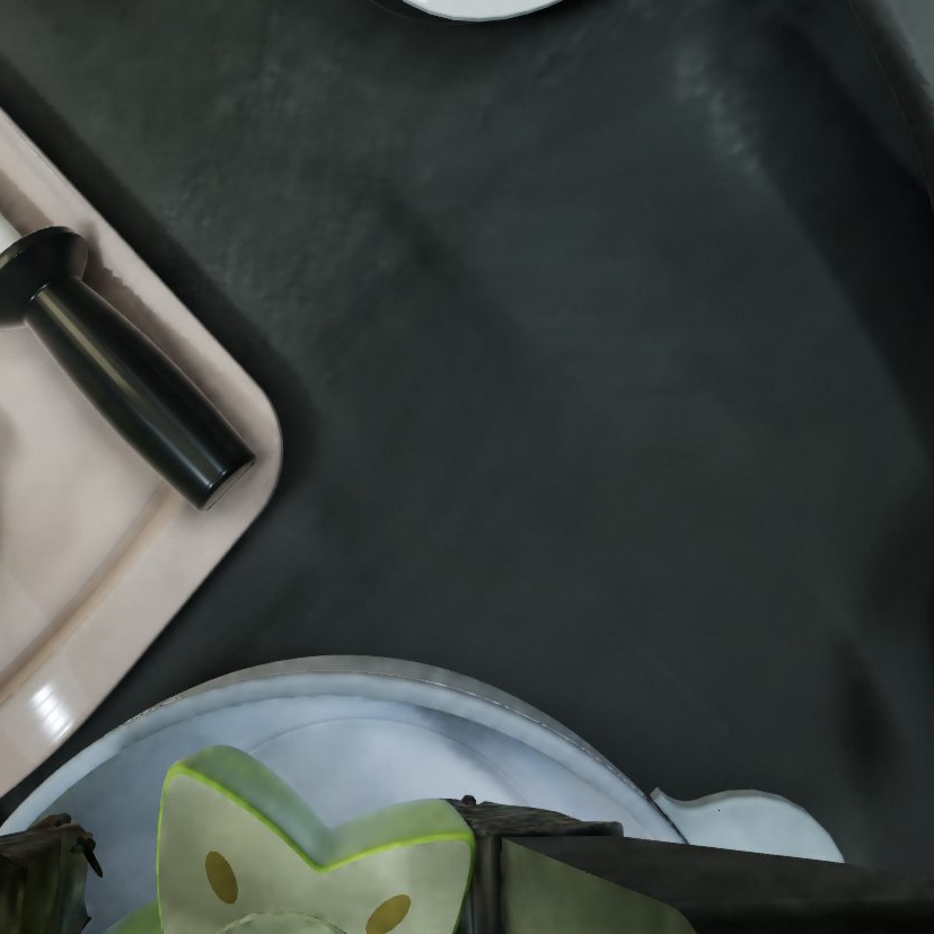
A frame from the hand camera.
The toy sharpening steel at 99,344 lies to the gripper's left.
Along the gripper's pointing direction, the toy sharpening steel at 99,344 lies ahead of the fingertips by 4.8 cm.
